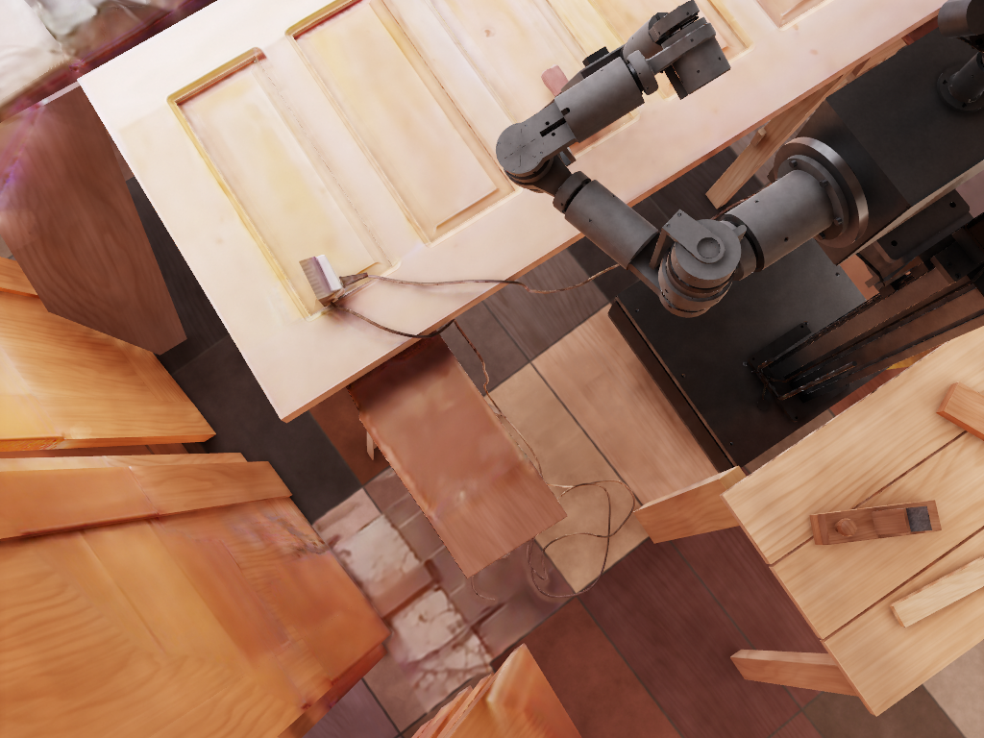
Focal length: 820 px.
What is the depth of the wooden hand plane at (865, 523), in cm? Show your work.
Actual span ≈ 23.6 cm
Edge pixels: (812, 530), (938, 515)
Span in the image = √((938 − 812)² + (530 − 515)²) = 127 px
Depth = focal length × actual span / span in the image = 820 × 23.6 / 127 = 152.4 cm
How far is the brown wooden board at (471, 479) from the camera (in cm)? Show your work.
Actual span ≈ 41.9 cm
Edge pixels: (389, 358), (517, 547)
Span in the image = √((517 − 389)² + (547 − 358)²) = 228 px
Depth = focal length × actual span / span in the image = 820 × 41.9 / 228 = 150.7 cm
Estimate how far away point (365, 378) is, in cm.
153.3
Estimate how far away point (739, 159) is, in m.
2.319
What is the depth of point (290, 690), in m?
1.619
